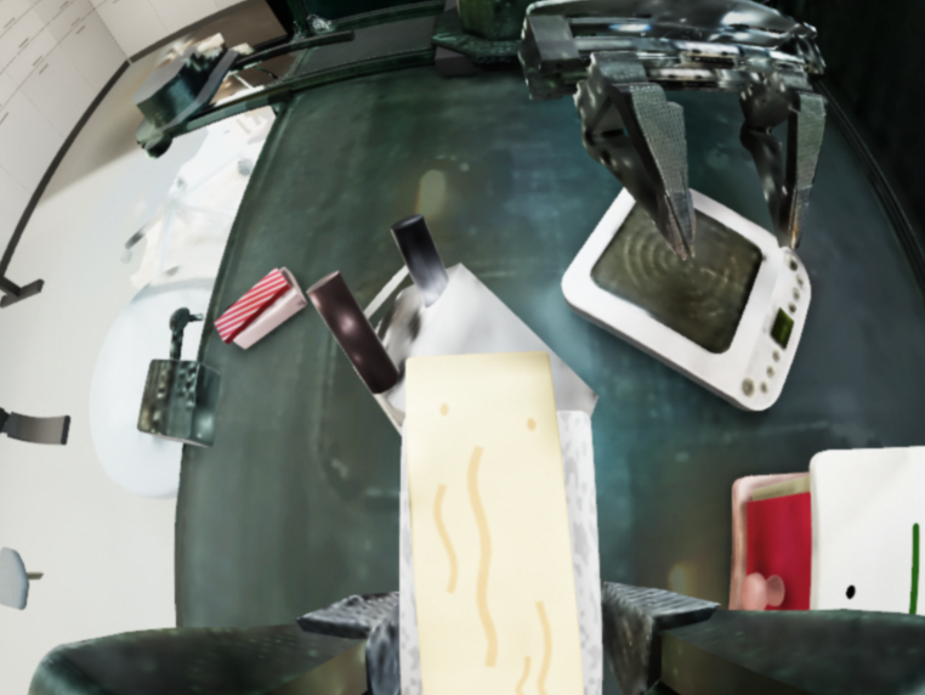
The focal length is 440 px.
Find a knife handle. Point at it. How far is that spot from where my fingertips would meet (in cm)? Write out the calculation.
Where the fingertips would meet: pixel (502, 635), depth ≈ 8.2 cm
Knife handle: pixel (407, 232), depth ≈ 17.9 cm
Forward = object depth − fingertip depth = 17.9 − 8.2 = 9.7 cm
Right of the fingertips ≈ -4.0 cm
Down from the fingertips ≈ -11.5 cm
Total distance = √(forward² + right² + down²) = √(9.7² + (-4.0)² + (-11.5)²) = 15.6 cm
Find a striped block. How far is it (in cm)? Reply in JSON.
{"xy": [245, 314], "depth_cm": 32.1}
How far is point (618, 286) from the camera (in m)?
0.301
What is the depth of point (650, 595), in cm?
6.8
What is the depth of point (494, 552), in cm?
6.6
